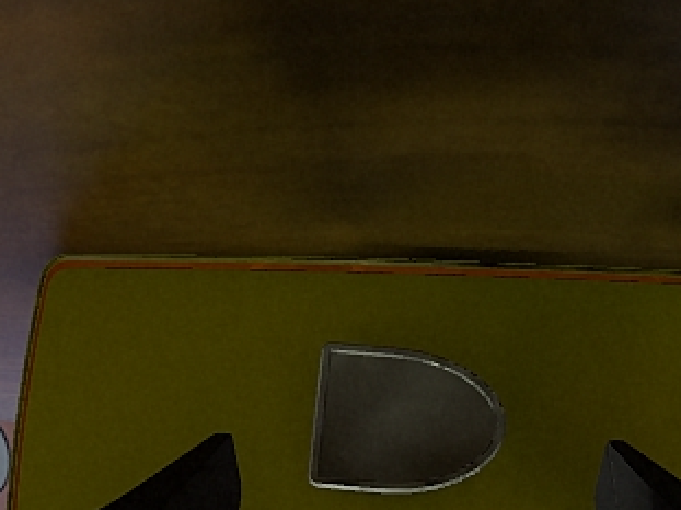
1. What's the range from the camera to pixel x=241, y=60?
9.3 centimeters from the camera.
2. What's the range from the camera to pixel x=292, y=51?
9.1 centimeters from the camera.
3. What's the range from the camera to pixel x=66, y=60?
9.3 centimeters from the camera.
